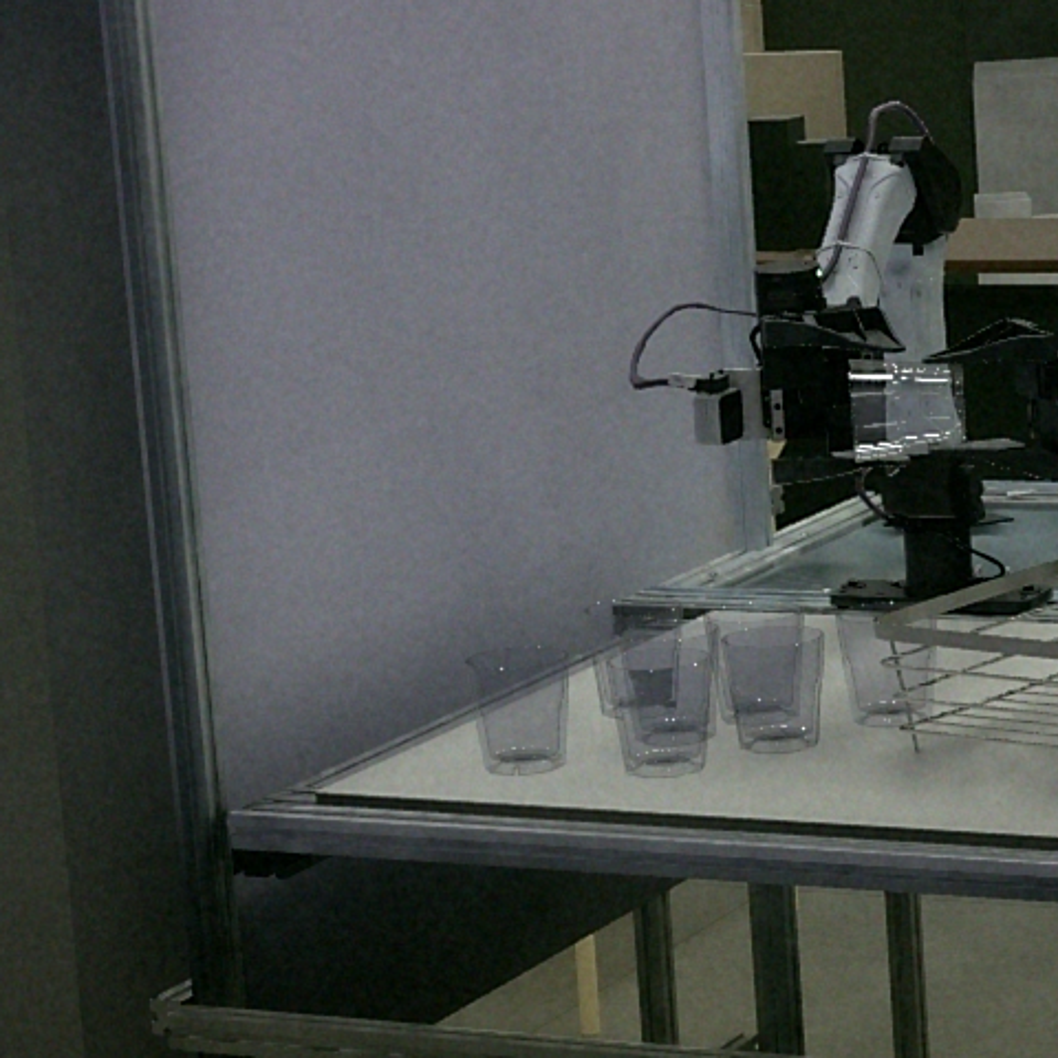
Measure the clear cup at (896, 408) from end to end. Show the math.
True size: about 9.0 cm
Edge pixels: (851, 411), (962, 404)
Size in pixels = sqrt((962 - 851)^2 + (411 - 404)^2) = 111 px
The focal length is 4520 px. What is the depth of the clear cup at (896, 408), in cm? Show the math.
Depth = focal length * true size / size in pixels = 4520 * 9.0 / 111 = 366.5 cm
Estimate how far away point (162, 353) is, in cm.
353.7
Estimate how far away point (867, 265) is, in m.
3.903
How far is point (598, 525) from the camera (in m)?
4.242
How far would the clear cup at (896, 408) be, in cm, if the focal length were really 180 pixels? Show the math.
Depth = focal length * true size / size in pixels = 180 * 9.0 / 111 = 14.6 cm
